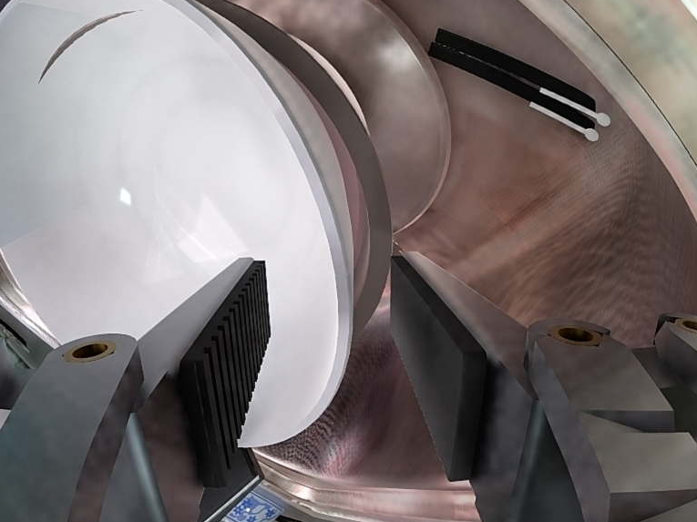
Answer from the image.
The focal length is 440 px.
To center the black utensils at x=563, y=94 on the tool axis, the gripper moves 12 centimeters to the right and 8 centimeters up.
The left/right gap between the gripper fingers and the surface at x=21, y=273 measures 16 centimeters to the left.
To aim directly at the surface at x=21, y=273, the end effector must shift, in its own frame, down.
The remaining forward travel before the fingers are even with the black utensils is 9 centimeters.
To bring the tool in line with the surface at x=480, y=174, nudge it right.
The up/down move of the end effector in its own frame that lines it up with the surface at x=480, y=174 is 3 centimeters up.
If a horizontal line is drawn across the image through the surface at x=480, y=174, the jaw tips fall below it.
